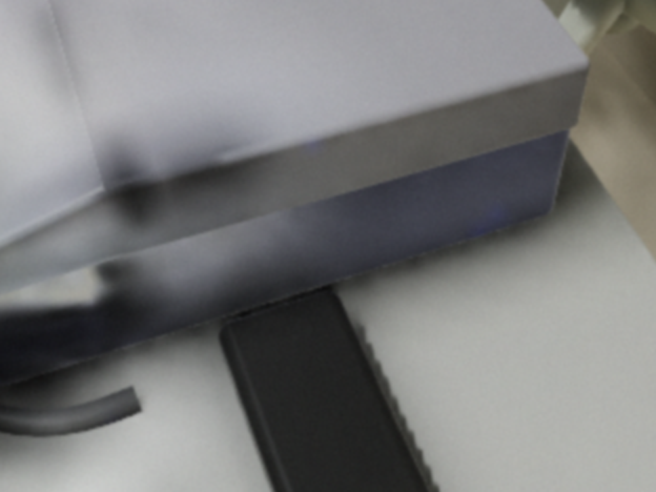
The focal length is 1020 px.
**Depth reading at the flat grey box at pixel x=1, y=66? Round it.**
About 18 centimeters.

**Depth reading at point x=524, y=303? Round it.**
About 21 centimeters.

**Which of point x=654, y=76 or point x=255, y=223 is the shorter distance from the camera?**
Point x=255, y=223.

